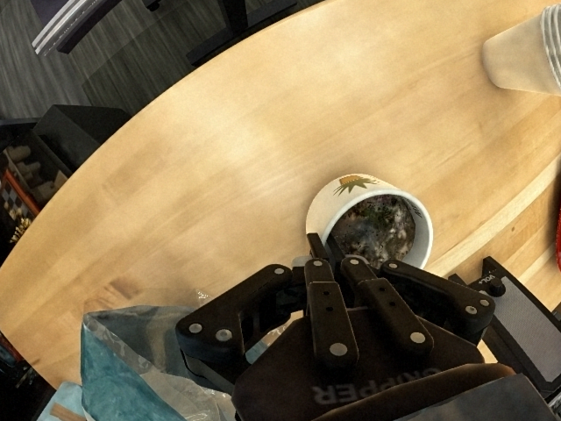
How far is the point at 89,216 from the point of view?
8.18 inches

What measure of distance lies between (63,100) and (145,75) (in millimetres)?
536

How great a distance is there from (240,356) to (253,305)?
2.4 centimetres

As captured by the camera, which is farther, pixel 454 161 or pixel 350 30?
pixel 454 161

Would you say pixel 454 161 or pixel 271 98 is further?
pixel 454 161

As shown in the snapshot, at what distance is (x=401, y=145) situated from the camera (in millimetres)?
208

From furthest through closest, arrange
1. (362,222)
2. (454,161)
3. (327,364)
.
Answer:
1. (454,161)
2. (362,222)
3. (327,364)

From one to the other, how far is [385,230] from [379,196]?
0.084 ft

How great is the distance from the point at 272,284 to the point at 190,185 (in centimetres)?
13.2

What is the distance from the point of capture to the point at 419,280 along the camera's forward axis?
106 mm

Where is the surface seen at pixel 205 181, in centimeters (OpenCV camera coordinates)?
(-5.9, -2.3, 20.7)

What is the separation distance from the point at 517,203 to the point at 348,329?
31.0cm

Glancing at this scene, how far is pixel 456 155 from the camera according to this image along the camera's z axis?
21.4 cm

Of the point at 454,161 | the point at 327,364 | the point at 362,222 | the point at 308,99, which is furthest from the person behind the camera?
the point at 454,161

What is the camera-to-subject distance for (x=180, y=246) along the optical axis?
0.727 ft

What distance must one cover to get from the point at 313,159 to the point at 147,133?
13.4 cm

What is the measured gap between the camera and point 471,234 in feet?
0.786

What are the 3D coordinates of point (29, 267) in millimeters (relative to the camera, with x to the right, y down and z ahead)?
(-300, 67, 218)

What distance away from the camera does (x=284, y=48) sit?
18.1cm

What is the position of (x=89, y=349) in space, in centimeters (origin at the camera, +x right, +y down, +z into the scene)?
(-12.1, 8.9, 12.6)

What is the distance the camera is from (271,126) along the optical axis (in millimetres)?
198

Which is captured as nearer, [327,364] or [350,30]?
[327,364]

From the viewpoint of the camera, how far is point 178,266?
22.7 centimetres
